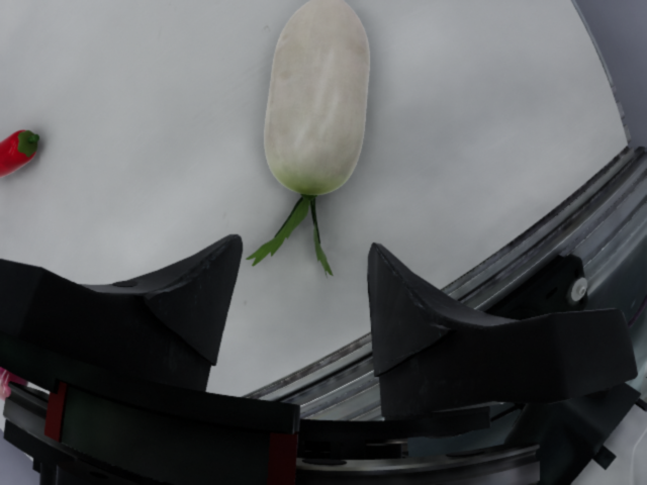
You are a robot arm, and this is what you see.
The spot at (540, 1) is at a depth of 17.5 centimetres.
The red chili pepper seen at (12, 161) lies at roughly 16.5 centimetres from the camera.
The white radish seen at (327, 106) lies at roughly 14.9 centimetres from the camera.
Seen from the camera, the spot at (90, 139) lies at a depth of 19.5 centimetres.
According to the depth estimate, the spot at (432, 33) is 18.7 centimetres from the camera.
